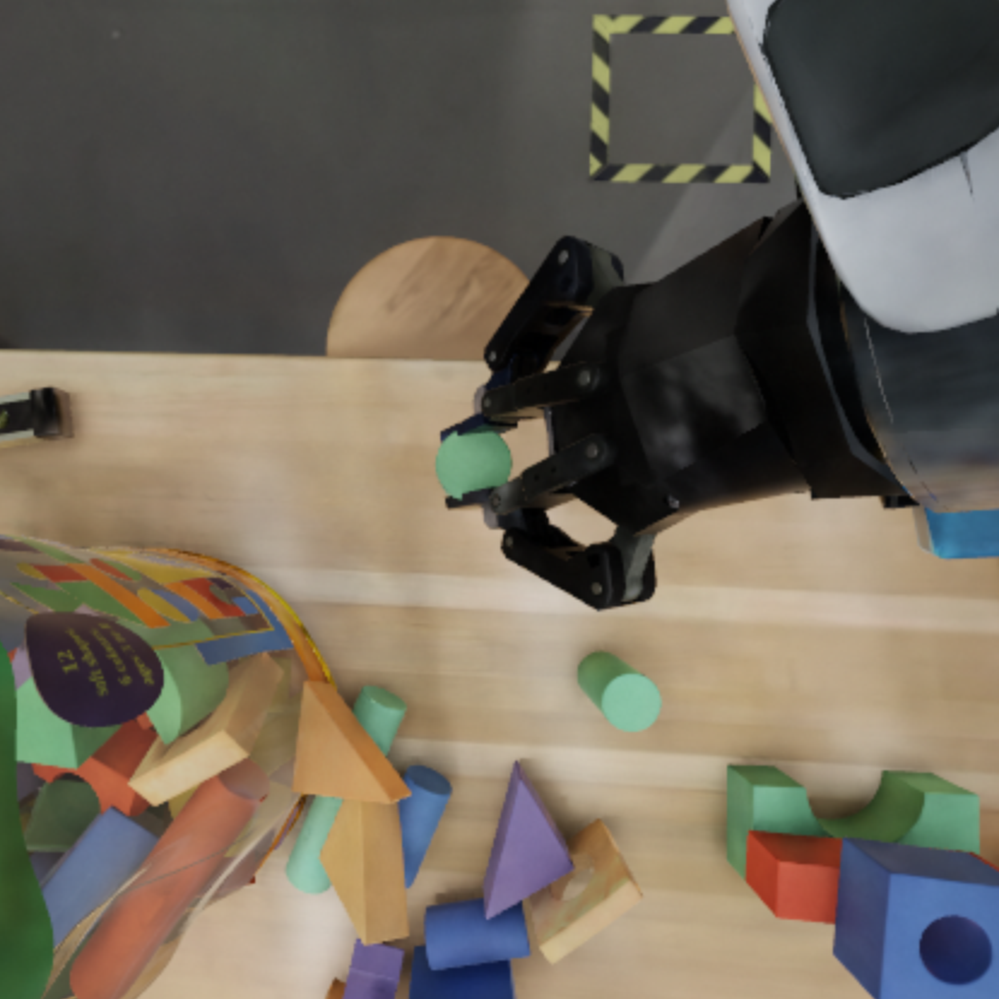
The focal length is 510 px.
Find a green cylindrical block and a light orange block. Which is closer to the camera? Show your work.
Green cylindrical block: pixel (480, 456), depth ≈ 24.5 cm
Light orange block: pixel (367, 841), depth ≈ 34.8 cm
Depths: 24.5 < 34.8
Closer: green cylindrical block
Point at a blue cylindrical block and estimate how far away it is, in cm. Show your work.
Pixel: (499, 935)
Endpoints: (426, 938), (525, 924)
Apparent span = √((525 − 426)² + (938 − 924)²) = 100 px
Physical span ≈ 7.3 cm
Depth = focal length × physical span / apparent span = 510 × 7.3 / 100 = 37.2 cm
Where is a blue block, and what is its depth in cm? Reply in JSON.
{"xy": [956, 927], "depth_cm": 30.0}
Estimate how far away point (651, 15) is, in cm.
144.2
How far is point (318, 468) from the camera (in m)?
0.422
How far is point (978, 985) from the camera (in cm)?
28.0
